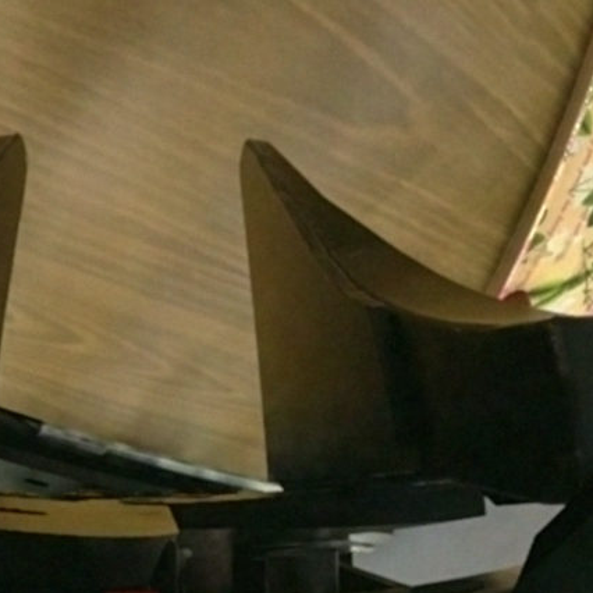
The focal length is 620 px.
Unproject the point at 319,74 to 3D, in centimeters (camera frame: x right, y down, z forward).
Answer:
(1.0, -7.9, 21.2)

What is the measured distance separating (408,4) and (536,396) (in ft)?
0.635

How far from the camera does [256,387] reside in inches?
13.32

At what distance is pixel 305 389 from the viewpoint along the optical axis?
0.314 feet

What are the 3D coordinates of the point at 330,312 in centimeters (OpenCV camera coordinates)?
(0.4, 0.2, 8.1)

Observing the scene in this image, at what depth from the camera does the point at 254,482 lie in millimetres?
424

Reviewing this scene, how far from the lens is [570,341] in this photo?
0.126 ft

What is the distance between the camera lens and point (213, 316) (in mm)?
290

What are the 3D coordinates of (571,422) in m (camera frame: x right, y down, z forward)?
(0.018, 0.008, 0.037)

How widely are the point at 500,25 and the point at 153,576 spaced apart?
9.18 inches

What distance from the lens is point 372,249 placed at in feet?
0.302

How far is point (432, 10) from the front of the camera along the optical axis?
0.666ft

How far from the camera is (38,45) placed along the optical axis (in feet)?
0.585

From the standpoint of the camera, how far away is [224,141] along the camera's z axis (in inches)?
8.78
